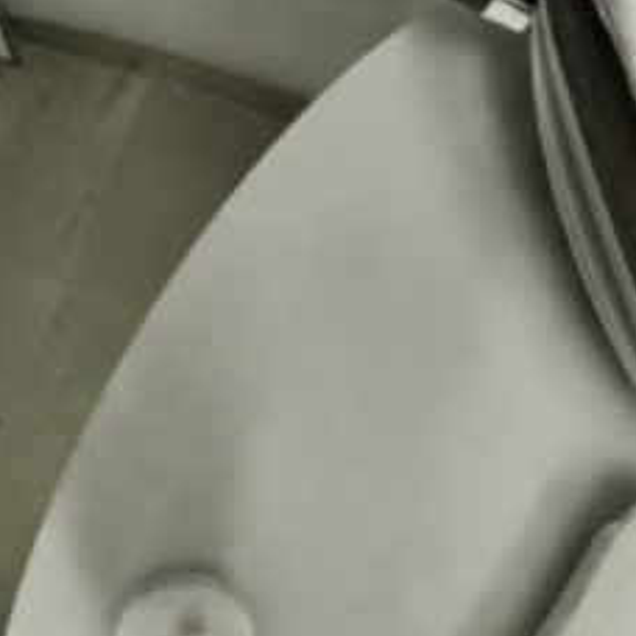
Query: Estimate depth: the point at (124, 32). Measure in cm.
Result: About 78.7 cm.
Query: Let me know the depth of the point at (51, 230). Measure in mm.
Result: The depth is 844 mm.
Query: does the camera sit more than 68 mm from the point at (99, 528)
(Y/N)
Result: Y.
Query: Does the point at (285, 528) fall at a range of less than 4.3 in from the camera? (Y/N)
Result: N.
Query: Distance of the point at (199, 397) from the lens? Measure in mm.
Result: Looks like 168 mm.
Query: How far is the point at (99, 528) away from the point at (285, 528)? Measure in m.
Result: Straight line: 0.058 m.
